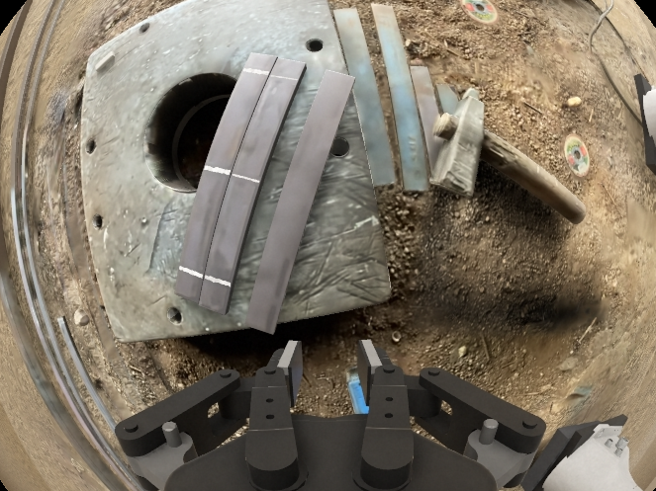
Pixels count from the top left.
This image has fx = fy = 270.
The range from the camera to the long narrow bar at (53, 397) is 31.3 cm.
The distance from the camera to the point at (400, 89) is 25.5 cm.
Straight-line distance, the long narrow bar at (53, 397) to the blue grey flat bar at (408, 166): 79.4 cm.
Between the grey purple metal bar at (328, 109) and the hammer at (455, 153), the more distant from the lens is the hammer.
